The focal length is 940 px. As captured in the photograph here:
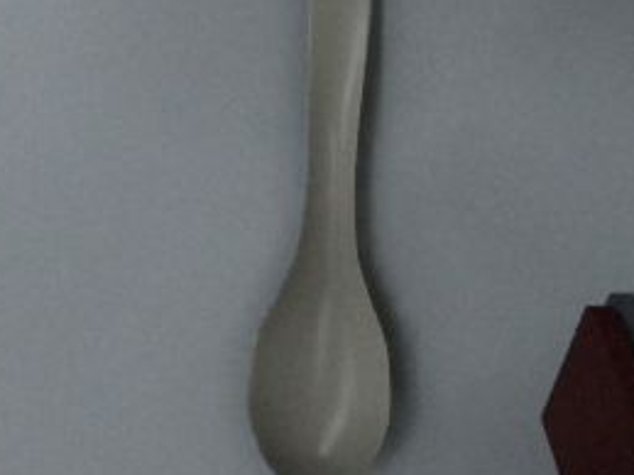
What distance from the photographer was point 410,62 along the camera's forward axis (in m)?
0.227

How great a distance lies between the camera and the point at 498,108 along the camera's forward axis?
228 mm

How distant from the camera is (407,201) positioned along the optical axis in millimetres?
239

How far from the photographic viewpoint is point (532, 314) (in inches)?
9.58

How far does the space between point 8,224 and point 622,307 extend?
188 mm

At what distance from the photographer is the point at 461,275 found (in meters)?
0.243

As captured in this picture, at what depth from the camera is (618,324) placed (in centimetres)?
11.4

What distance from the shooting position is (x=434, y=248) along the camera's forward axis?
24.2 cm

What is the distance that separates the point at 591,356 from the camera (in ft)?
0.377

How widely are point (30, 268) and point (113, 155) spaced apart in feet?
0.143

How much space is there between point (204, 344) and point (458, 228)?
76mm

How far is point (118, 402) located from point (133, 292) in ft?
0.115

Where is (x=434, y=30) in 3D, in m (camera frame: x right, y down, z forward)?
(0.027, -0.049, 0.224)

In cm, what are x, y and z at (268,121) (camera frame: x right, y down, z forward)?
(-1.3, -3.0, 23.7)

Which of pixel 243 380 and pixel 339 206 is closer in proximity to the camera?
pixel 339 206
